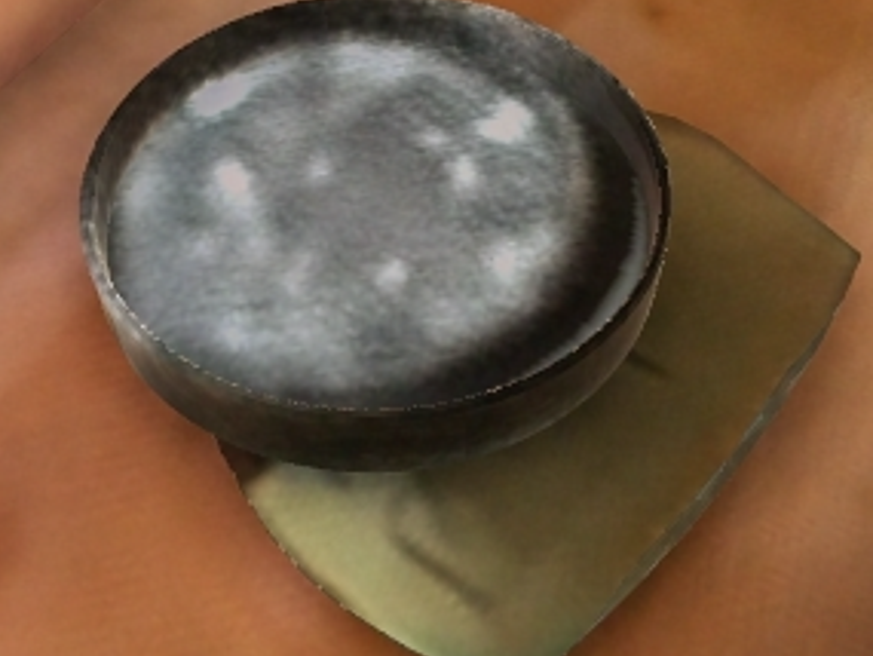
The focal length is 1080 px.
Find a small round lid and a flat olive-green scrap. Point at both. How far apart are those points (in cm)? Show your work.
Small round lid: pixel (464, 240), depth ~ 17.6 cm
Flat olive-green scrap: pixel (519, 599), depth ~ 14.2 cm
Offset across the image ~ 4.7 cm
Depth offset = 17.6 - 14.2 = 3.4 cm
Distance = sqrt(offset across the image**2 + depth offset**2) = sqrt(4.7**2 + 3.4**2) = 5.8 cm
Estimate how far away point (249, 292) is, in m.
0.166
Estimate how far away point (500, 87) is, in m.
0.201
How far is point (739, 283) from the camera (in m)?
0.184
